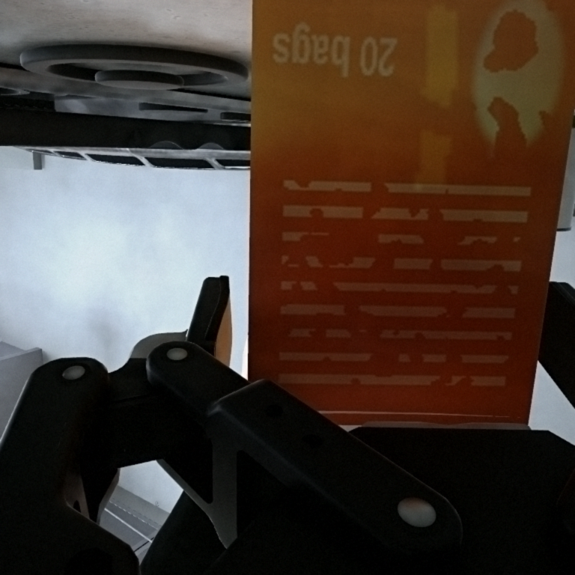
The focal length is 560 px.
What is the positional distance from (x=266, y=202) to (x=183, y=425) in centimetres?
5.1

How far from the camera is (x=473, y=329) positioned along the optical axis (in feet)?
0.440

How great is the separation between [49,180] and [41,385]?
115.8 cm

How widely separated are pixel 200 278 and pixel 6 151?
57.3cm

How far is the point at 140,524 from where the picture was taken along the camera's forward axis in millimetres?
1084

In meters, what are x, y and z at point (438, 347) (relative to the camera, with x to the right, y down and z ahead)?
(0.036, 0.015, 0.135)

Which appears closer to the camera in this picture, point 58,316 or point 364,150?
point 364,150

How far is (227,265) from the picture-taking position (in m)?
0.909

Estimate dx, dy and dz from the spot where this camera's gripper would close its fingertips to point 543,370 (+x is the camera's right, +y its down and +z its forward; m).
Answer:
(0.275, 0.098, 0.486)

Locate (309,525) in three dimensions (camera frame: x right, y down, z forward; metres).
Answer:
(0.003, 0.033, 0.078)

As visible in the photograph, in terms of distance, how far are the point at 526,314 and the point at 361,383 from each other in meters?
0.043

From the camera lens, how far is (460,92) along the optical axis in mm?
121

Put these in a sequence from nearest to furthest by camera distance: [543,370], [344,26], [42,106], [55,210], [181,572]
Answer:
[344,26] < [181,572] < [543,370] < [42,106] < [55,210]

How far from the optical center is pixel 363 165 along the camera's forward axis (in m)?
0.124

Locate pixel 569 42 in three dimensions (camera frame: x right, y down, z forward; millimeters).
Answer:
(60, -52, 119)

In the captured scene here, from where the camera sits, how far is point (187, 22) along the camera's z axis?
191 mm

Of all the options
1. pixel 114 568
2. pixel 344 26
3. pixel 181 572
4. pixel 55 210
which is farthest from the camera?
pixel 55 210

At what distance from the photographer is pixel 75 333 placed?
1.192 metres

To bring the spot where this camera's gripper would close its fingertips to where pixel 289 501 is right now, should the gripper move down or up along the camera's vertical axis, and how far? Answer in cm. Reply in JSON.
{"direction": "down", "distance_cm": 3.1}

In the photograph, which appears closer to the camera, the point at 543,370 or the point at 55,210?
the point at 543,370

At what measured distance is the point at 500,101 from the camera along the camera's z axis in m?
0.121

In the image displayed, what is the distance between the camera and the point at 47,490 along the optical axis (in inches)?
3.11

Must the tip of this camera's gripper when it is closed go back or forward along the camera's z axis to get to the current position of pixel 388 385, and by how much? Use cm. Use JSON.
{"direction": "back", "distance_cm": 3.4}

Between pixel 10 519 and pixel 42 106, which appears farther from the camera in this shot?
pixel 42 106

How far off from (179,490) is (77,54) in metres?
0.993

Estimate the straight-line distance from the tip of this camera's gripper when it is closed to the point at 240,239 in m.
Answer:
0.723
